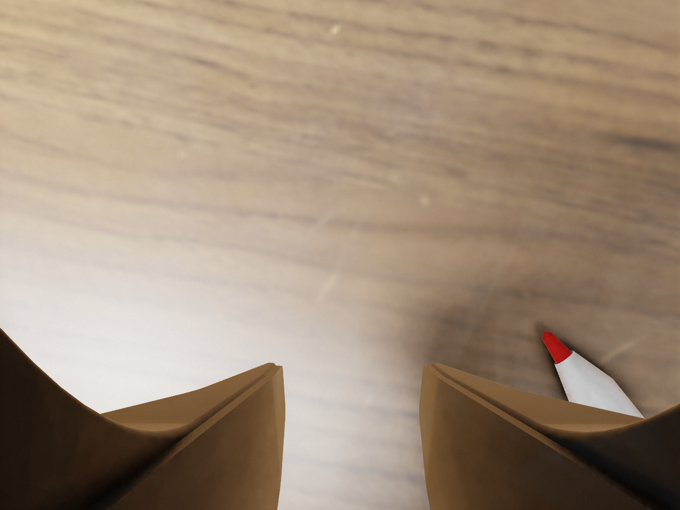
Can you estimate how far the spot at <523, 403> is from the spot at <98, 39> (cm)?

around 14.8 cm

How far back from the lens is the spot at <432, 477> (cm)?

around 11.3 cm

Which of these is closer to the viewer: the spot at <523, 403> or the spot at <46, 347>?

the spot at <523, 403>

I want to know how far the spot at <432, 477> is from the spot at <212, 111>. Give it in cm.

around 10.6 cm

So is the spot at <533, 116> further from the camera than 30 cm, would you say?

no

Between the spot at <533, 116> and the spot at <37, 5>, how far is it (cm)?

around 12.0 cm

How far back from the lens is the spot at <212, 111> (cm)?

around 18.5 cm

